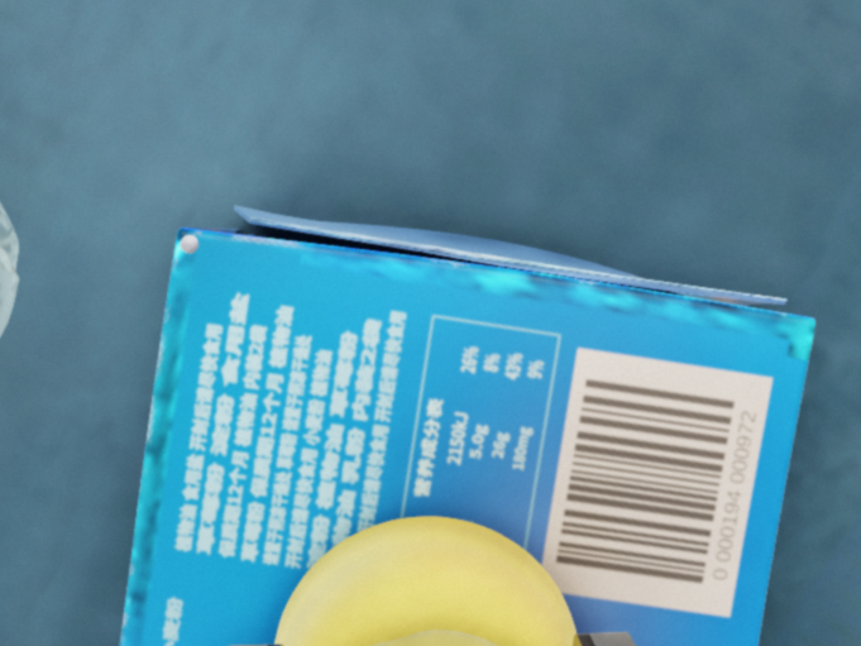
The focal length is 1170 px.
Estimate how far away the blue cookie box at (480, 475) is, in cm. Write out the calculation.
True size ~ 9.6 cm
Edge pixels: (146, 432), (779, 515)
Size in the image = sqrt((779 - 146)**2 + (515 - 432)**2) = 638 px
Depth = focal length * true size / size in the image = 1170 * 9.6 / 638 = 17.6 cm
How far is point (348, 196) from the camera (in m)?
0.218
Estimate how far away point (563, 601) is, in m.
0.174
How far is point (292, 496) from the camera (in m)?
0.174
